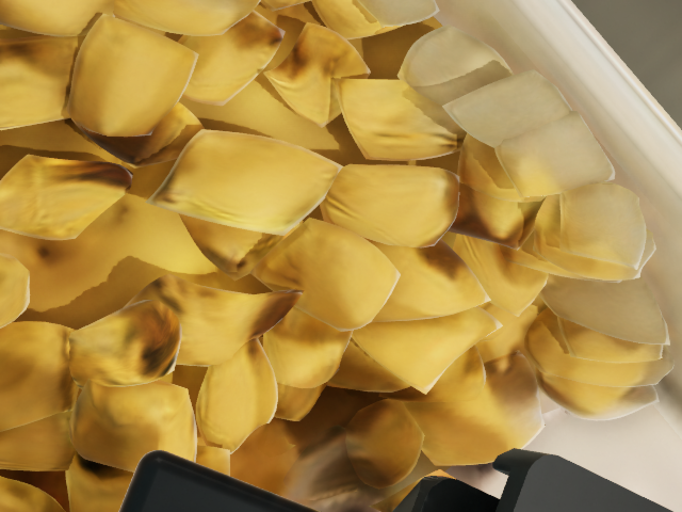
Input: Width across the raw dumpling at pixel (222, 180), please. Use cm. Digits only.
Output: 2.1
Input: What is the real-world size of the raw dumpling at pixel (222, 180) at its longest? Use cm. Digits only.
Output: 3.4
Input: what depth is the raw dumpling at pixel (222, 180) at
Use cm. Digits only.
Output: 51.4
